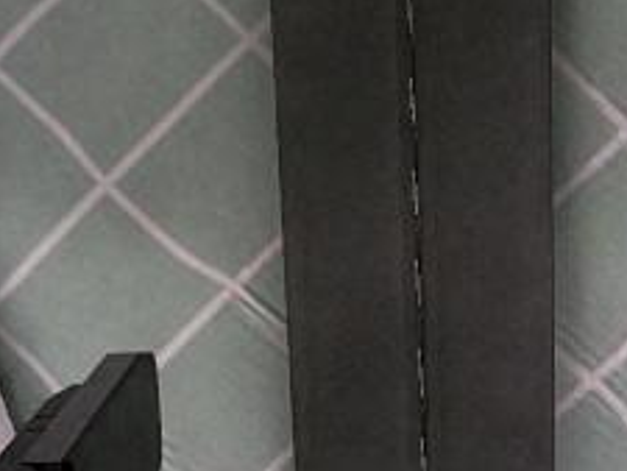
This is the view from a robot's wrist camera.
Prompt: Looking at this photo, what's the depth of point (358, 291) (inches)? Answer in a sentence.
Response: In camera coordinates, point (358, 291) has a depth of 7.6 in.

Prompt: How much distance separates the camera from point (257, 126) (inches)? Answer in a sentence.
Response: The distance between the lens and point (257, 126) is 8.0 in.

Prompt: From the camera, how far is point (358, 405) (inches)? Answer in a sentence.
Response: From the viewpoint of this photo, point (358, 405) is 7.9 in away.

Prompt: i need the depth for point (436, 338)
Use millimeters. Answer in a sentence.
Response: Seen from the camera, point (436, 338) lies at a depth of 196 mm.

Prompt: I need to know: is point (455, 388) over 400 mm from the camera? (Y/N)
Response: N

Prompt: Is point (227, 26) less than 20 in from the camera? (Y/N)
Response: Y

